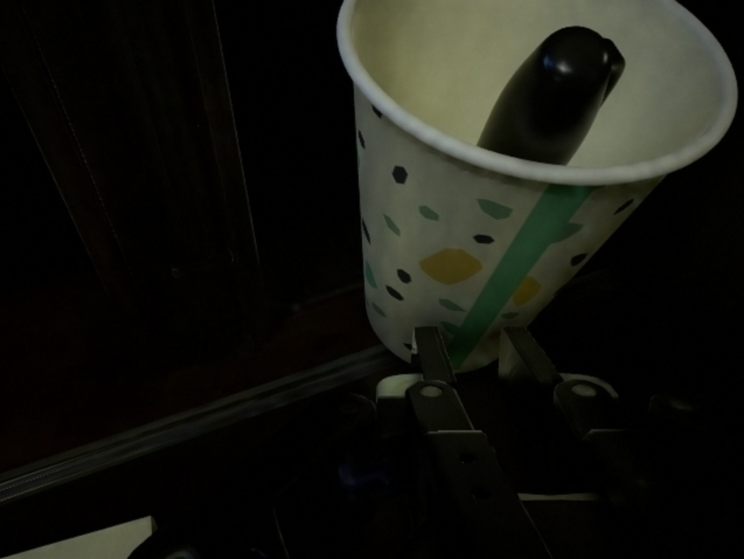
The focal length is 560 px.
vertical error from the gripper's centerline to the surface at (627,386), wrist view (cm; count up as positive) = -2
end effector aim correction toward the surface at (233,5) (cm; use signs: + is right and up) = (-11, 13)
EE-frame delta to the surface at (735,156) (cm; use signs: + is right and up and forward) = (8, 6, 1)
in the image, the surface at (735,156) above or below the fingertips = above
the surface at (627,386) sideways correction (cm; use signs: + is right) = 6
